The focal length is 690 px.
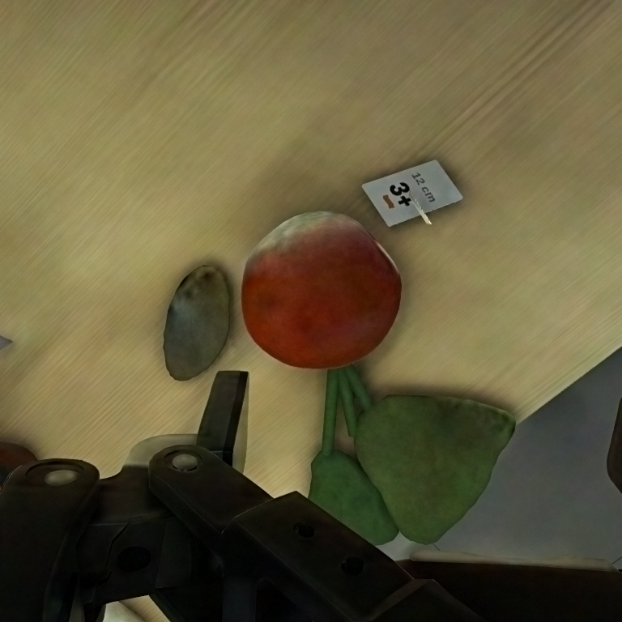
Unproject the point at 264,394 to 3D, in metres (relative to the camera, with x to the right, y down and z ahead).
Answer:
(-0.028, 0.050, 0.417)

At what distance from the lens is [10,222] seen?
0.435 metres

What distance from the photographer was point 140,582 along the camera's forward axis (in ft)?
0.359

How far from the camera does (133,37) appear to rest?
0.400 metres

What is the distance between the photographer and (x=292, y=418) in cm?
41.5

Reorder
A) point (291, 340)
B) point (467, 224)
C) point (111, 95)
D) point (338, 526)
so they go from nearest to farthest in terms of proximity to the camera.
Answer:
point (338, 526) < point (291, 340) < point (467, 224) < point (111, 95)

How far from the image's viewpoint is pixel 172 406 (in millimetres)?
431

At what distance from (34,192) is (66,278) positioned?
56mm

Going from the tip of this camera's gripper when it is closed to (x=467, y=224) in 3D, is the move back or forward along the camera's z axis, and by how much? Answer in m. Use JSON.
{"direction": "forward", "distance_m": 0.203}

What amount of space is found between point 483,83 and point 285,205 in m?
0.125

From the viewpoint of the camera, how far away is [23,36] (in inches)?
16.29

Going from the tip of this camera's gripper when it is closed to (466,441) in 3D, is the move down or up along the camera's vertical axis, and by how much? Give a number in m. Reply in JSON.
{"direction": "down", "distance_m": 0.051}

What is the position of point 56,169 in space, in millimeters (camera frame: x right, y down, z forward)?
(-155, -86, 423)

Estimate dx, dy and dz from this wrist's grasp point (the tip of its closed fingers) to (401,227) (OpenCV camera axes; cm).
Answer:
(2.2, -6.7, 21.1)

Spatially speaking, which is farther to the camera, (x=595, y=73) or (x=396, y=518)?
(x=396, y=518)

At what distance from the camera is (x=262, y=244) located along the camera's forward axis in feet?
1.148

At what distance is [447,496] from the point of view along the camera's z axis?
390 mm

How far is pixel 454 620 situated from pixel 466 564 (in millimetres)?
22

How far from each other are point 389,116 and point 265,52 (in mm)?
78

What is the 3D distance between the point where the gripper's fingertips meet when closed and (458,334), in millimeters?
220

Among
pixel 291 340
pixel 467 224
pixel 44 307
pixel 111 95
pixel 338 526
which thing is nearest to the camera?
pixel 338 526

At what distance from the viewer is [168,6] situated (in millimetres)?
392

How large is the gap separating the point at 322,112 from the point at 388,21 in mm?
58

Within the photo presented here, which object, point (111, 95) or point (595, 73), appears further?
point (111, 95)

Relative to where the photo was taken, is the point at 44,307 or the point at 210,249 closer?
the point at 210,249

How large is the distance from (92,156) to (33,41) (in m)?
0.076

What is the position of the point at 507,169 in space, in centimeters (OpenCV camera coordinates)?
(10.4, -7.5, 36.7)
